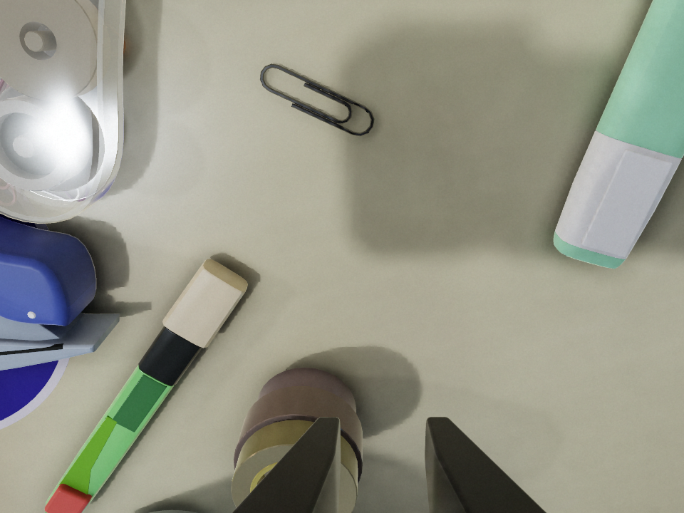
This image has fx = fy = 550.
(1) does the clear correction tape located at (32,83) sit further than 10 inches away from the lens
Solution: No.
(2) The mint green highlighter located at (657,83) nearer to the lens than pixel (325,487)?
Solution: No.
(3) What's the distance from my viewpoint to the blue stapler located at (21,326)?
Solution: 17.2 centimetres.
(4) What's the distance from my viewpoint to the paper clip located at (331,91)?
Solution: 15.8 centimetres.
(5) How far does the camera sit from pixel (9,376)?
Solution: 20.4 centimetres.
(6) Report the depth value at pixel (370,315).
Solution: 18.8 centimetres.
